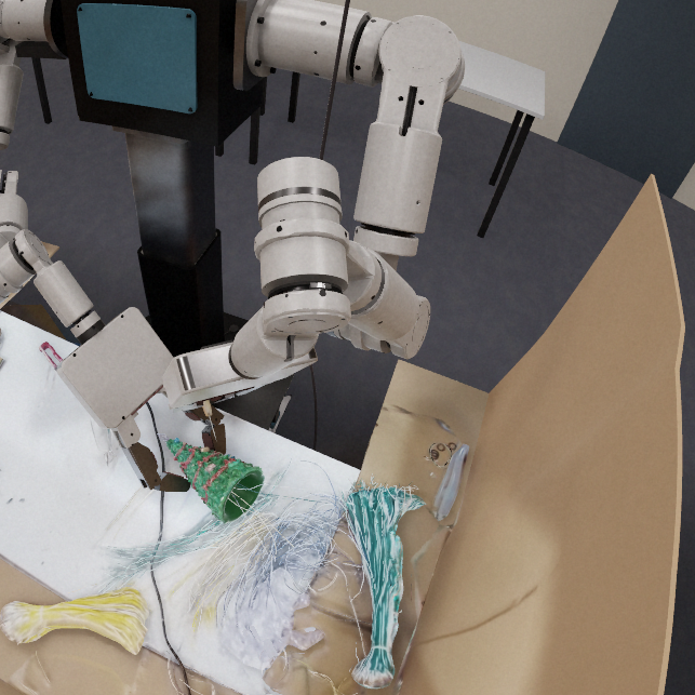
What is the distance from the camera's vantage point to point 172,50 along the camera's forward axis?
2.218 ft

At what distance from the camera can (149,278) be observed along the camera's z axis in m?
1.116

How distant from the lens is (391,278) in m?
0.508

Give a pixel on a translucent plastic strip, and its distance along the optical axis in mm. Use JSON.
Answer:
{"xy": [443, 504], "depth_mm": 871}

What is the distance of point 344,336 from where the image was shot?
728 mm

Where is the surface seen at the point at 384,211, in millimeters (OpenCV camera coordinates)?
(45, -167, 645)

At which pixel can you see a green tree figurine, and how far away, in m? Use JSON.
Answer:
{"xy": [231, 500], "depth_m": 0.784}

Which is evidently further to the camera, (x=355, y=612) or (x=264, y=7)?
(x=355, y=612)

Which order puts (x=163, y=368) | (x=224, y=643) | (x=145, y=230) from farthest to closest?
(x=145, y=230)
(x=163, y=368)
(x=224, y=643)

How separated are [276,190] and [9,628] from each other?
2.330ft

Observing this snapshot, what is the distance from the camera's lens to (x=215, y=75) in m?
0.699

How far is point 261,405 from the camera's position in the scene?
58.76 inches

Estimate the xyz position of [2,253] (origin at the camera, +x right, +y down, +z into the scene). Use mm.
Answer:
(-491, -150, 659)

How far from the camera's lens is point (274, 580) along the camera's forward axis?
75.2 centimetres

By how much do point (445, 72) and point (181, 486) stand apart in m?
0.705

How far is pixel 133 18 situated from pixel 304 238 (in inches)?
21.93

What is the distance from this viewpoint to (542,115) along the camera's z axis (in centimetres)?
197.4

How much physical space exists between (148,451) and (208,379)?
315 millimetres

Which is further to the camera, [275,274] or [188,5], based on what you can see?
[188,5]
